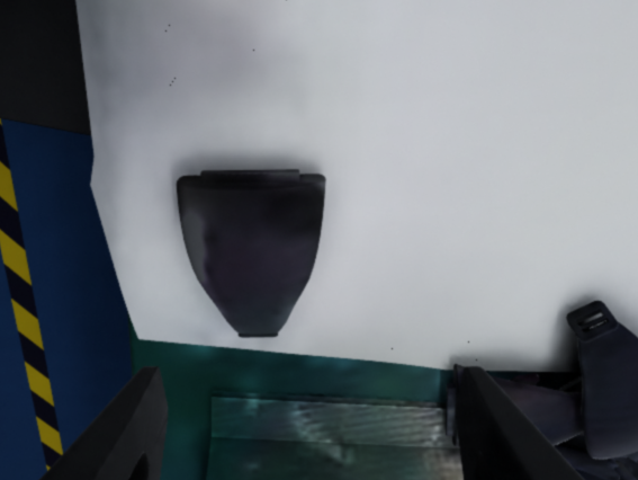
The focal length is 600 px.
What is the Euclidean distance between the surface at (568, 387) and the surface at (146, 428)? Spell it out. seventeen centimetres
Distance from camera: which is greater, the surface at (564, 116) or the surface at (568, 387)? the surface at (568, 387)
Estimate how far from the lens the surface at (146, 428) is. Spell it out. ten centimetres
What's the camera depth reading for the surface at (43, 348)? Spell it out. one hundred twenty-eight centimetres
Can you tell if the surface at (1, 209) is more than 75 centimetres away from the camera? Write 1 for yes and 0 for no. 1
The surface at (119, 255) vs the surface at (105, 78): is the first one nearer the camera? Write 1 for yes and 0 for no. 0
